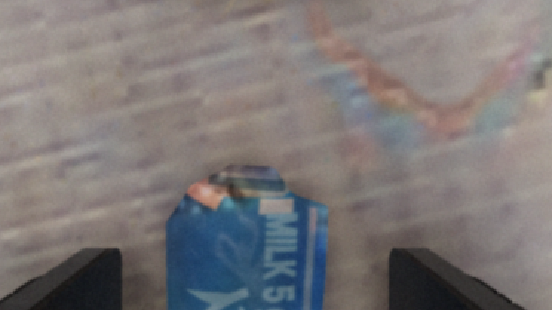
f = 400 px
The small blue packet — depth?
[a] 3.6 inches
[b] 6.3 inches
a
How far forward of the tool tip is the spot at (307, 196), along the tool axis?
0.6 inches
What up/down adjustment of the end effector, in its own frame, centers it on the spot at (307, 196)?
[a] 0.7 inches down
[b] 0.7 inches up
b
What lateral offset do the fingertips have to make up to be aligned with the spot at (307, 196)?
0.5 inches to the right
